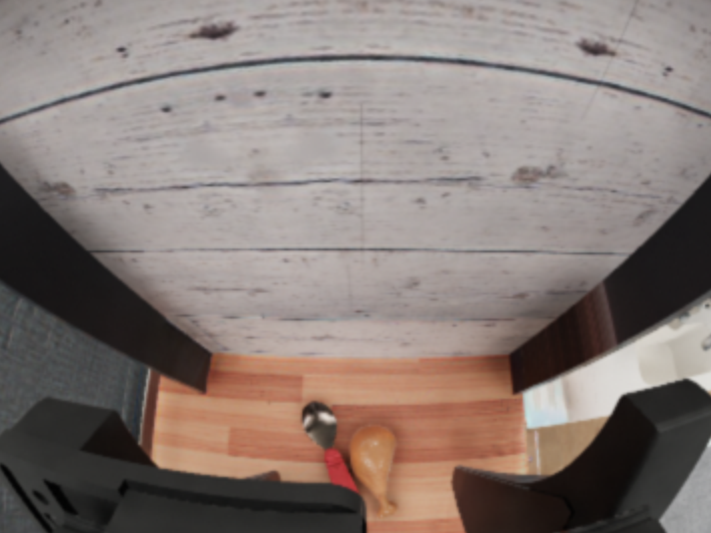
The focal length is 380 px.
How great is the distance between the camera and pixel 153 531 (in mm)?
30

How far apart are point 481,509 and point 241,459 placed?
306mm

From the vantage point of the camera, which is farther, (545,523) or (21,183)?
(21,183)

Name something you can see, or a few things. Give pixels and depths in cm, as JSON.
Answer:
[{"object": "spoon", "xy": [319, 427], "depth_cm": 35.5}]

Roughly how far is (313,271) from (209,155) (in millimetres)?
98

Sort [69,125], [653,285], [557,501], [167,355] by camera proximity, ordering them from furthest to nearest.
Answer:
1. [167,355]
2. [653,285]
3. [69,125]
4. [557,501]

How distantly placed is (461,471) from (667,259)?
149 millimetres

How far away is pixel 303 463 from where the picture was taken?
0.340 m

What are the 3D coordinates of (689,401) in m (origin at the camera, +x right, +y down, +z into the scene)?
(0.055, 0.022, 0.043)

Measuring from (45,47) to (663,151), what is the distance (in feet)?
0.724

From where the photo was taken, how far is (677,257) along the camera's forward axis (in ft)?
0.470

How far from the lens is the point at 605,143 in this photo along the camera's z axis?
0.113m

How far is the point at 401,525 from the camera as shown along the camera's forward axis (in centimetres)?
30.9

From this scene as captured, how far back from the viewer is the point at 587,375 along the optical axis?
1.213ft

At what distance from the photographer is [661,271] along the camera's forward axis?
15.6cm

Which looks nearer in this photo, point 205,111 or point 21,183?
point 205,111

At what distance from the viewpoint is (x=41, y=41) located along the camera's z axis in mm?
73

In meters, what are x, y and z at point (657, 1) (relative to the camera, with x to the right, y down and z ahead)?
(0.082, -0.072, 0.061)
